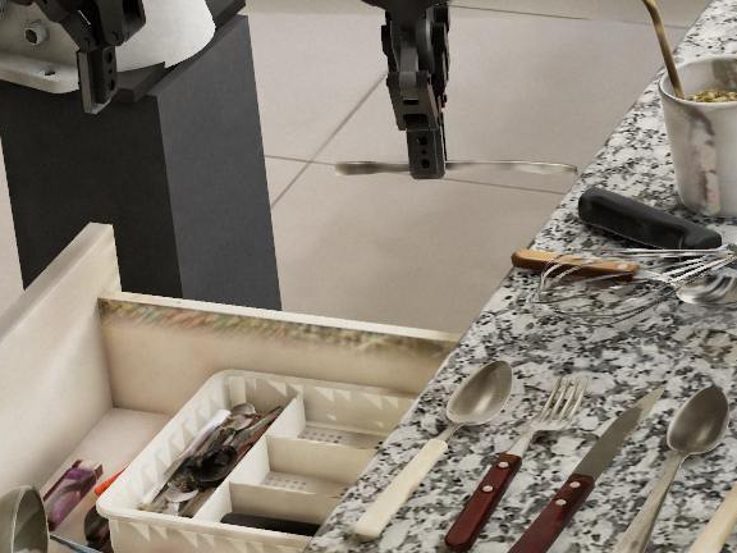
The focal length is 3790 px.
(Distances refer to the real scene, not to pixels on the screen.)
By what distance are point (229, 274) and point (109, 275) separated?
239 mm

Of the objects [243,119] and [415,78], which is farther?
[243,119]

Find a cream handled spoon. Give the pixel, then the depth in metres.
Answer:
(468, 402), 2.283 metres

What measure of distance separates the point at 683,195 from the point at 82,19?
59.6cm

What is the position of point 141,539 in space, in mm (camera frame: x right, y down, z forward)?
(-146, 169, 2444)

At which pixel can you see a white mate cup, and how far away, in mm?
[729,137], 2433 mm

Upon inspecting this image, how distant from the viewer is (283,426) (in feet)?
8.36

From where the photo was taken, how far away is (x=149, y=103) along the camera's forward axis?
2.72 m

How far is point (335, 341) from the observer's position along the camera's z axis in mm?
2550

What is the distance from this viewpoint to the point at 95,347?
261.8 cm

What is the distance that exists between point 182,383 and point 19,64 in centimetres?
28.8

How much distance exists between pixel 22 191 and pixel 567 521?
77.9cm

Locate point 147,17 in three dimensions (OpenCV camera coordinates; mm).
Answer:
(-159, -186, 2725)

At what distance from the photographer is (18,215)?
2.83 m

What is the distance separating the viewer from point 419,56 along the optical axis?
230.8 cm

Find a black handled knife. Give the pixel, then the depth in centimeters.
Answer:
(676, 236), 241.9 centimeters

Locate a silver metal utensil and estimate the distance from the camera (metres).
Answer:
[549, 169], 2.365 metres

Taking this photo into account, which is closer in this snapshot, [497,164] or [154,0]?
[497,164]

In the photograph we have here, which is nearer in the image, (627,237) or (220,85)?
(627,237)

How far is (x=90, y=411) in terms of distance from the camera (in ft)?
8.60

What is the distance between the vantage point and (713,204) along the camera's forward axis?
2460 millimetres
